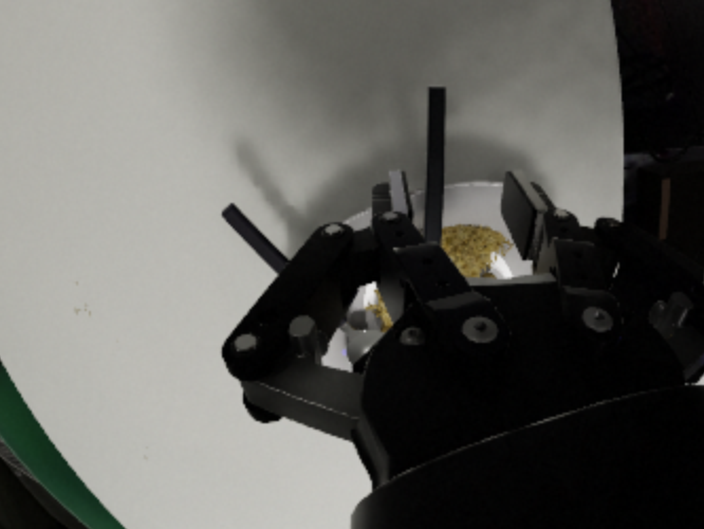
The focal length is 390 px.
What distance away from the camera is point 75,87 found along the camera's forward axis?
249 millimetres

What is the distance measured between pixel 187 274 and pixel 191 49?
176 millimetres

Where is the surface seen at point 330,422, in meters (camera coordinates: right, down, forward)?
(-0.005, 0.033, 0.078)

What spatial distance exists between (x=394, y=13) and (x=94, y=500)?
0.90 m

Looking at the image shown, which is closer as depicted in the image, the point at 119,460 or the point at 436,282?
the point at 436,282

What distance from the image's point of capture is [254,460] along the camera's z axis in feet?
1.31

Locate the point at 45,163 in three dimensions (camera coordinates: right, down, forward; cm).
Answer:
(-28.3, -8.4, 27.7)

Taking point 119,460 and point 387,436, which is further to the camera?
point 119,460

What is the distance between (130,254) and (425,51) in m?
0.29

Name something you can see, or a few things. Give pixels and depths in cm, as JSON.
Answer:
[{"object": "rice", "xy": [489, 244], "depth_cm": 26.8}]

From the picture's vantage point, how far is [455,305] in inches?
3.09

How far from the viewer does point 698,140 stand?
2.764ft

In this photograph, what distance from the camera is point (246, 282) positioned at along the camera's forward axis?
30.7 centimetres

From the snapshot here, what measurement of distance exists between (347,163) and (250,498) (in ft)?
1.41

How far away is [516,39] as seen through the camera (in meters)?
0.22

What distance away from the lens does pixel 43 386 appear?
15.74 inches

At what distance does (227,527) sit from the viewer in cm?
48.5
